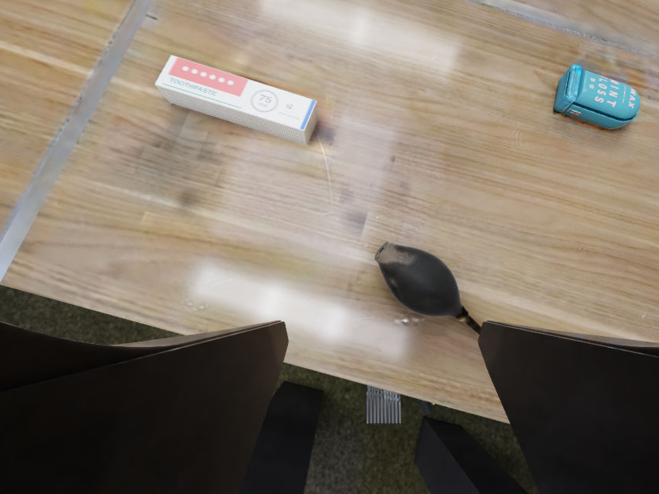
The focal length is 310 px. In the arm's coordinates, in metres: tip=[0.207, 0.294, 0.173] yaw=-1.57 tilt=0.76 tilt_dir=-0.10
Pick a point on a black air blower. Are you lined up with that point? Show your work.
Black air blower: pixel (435, 285)
Going straight down, the gripper lands at: (357, 314)
Gap right in the picture ≈ 0.061 m
Gap up in the picture ≈ 0.025 m
Picture right, in the arm's axes = (cos(yaw), sin(yaw)) = (cos(-1.57), sin(-1.57)) = (0.001, -1.000)
Picture up, in the arm's axes = (-sin(yaw), cos(yaw)) = (1.000, 0.001)
Move = gap right * picture right + gap up * picture up = 0.061 * (0.001, -1.000) + 0.025 * (1.000, 0.001) = (0.025, -0.061) m
Target = tip + move = (0.207, 0.294) + (0.025, -0.061) = (0.232, 0.233) m
Distance to move = sqrt(0.025^2 + (-0.061)^2) = 0.066 m
Lined up (within 0.02 m)? 0.066 >= 0.02, so no
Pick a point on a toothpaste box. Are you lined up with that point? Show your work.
Toothpaste box: pixel (271, 106)
Going straight down, the gripper lands at: (357, 314)
Gap right in the picture ≈ -0.085 m
Gap up in the picture ≈ 0.196 m
Picture right, in the arm's axes = (cos(yaw), sin(yaw)) = (cos(-1.57), sin(-1.57)) = (0.001, -1.000)
Picture up, in the arm's axes = (-sin(yaw), cos(yaw)) = (1.000, 0.001)
Move = gap right * picture right + gap up * picture up = -0.085 * (0.001, -1.000) + 0.196 * (1.000, 0.001) = (0.196, 0.085) m
Target = tip + move = (0.207, 0.294) + (0.196, 0.085) = (0.403, 0.379) m
Distance to move = sqrt(0.196^2 + 0.085^2) = 0.214 m
Lined up (within 0.02 m)? 0.214 >= 0.02, so no
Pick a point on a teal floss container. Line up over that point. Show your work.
Teal floss container: pixel (601, 108)
Going straight down, the gripper lands at: (357, 314)
Gap right in the picture ≈ 0.263 m
Gap up in the picture ≈ 0.219 m
Picture right, in the arm's axes = (cos(yaw), sin(yaw)) = (cos(-1.57), sin(-1.57)) = (0.001, -1.000)
Picture up, in the arm's axes = (-sin(yaw), cos(yaw)) = (1.000, 0.001)
Move = gap right * picture right + gap up * picture up = 0.263 * (0.001, -1.000) + 0.219 * (1.000, 0.001) = (0.219, -0.263) m
Target = tip + move = (0.207, 0.294) + (0.219, -0.263) = (0.426, 0.031) m
Distance to move = sqrt(0.219^2 + (-0.263)^2) = 0.342 m
Lined up before the move (within 0.02 m)? 0.342 >= 0.02, so no
